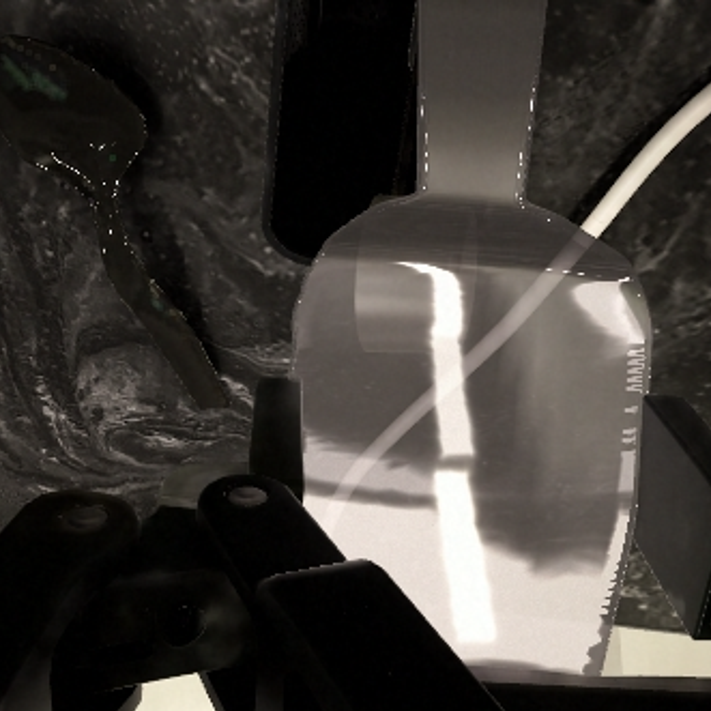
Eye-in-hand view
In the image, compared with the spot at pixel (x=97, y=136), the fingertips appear lower.
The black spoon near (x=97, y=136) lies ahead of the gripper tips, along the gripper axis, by 25.7 centimetres.
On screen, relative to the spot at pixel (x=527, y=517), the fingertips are higher.
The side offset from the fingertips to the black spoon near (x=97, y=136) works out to 10.4 centimetres left.
